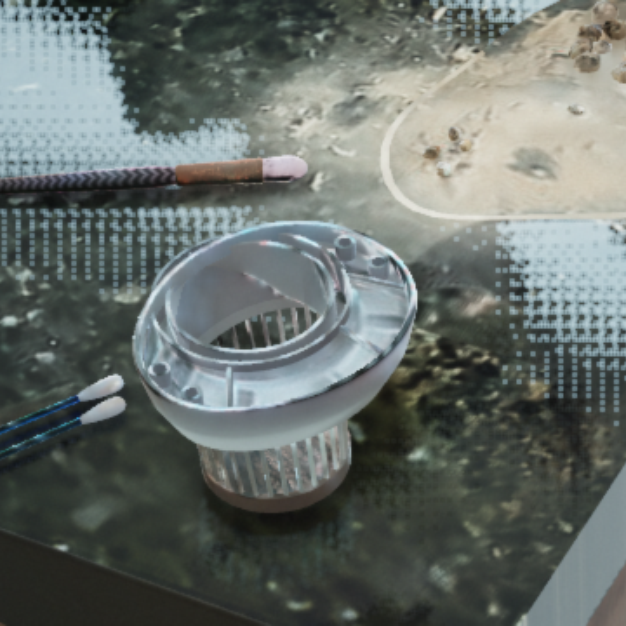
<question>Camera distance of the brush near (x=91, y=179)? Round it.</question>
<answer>The camera sees the brush near (x=91, y=179) at a depth of 120 cm.</answer>
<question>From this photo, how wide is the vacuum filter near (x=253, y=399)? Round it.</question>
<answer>To fit around the vacuum filter near (x=253, y=399), the fingers should spread 8 cm.</answer>
